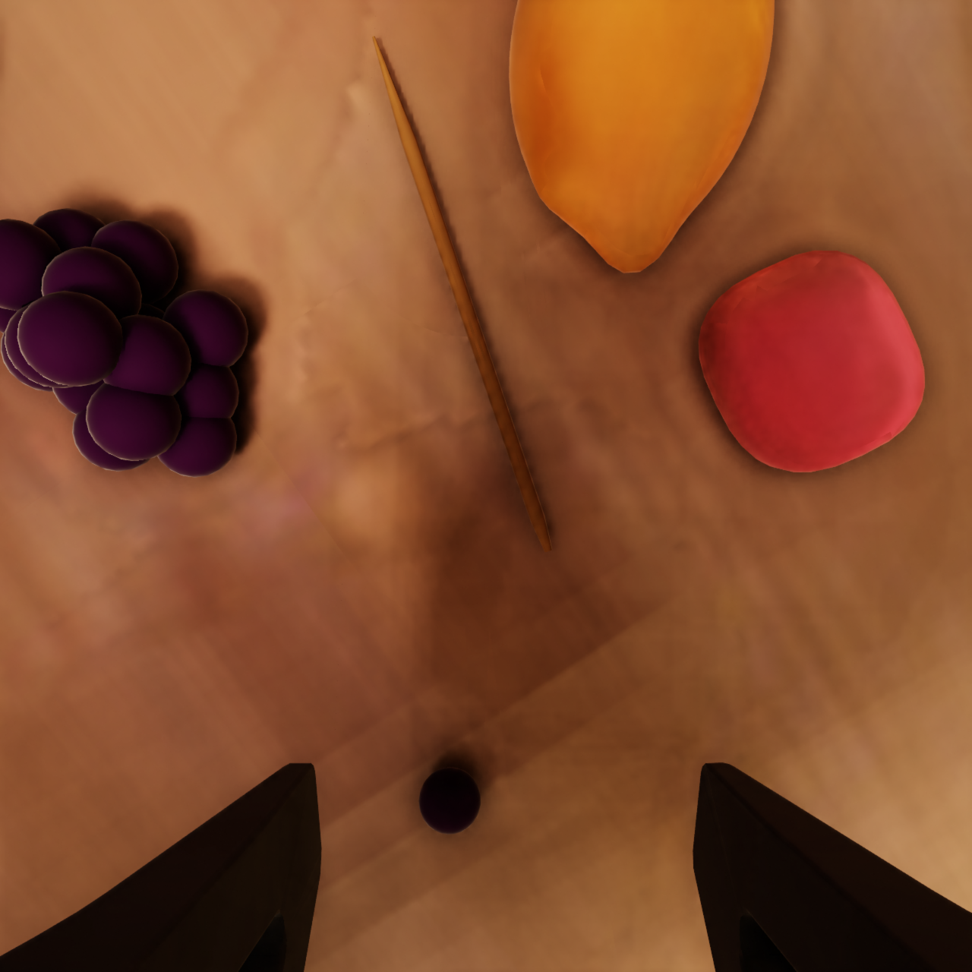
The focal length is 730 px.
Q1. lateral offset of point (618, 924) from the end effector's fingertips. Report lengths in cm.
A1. right by 1.9

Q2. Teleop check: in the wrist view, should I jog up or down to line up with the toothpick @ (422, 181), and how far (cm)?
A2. up by 6.9

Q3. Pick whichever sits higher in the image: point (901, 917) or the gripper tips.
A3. the gripper tips

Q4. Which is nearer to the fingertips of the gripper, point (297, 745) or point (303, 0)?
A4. point (297, 745)

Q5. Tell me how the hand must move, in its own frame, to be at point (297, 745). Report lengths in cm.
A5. left by 3.1, then down by 1.1, then forward by 2.7

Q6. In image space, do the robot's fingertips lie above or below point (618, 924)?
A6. above

